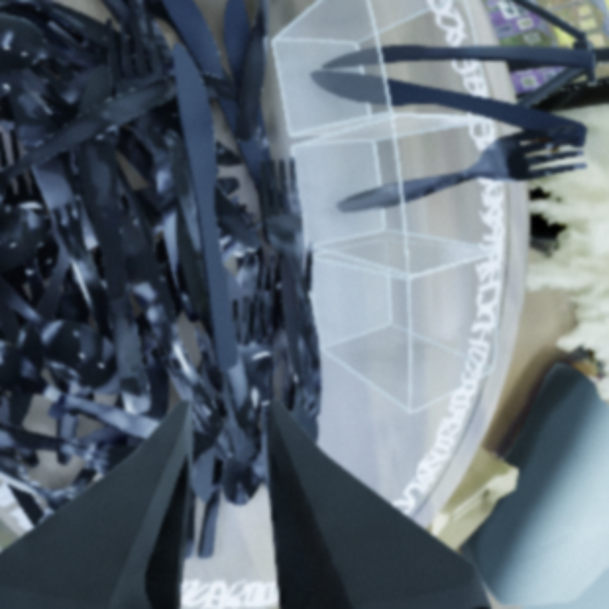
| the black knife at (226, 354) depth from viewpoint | 22.0 cm. |
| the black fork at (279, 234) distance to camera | 24.2 cm. |
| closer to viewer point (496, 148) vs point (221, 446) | Point (496, 148). |
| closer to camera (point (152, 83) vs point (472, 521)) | Point (152, 83). |
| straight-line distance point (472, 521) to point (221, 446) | 91.2 cm. |
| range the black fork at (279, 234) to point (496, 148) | 13.1 cm. |
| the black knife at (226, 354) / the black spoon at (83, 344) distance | 7.5 cm. |
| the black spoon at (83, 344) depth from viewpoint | 17.9 cm. |
